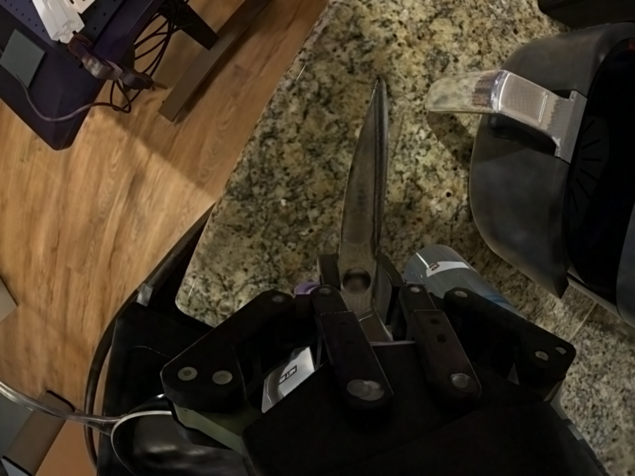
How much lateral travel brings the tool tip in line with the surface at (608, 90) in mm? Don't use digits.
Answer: Three hundred eleven millimetres to the right
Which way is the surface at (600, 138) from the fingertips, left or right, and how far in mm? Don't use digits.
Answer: Three hundred twenty-seven millimetres to the right
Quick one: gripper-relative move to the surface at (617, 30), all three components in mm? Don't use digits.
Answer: Two hundred eight millimetres to the right / one hundred seventy-five millimetres up / sixteen millimetres forward
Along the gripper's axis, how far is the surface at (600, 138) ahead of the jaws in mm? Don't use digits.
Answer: One hundred thirty-one millimetres
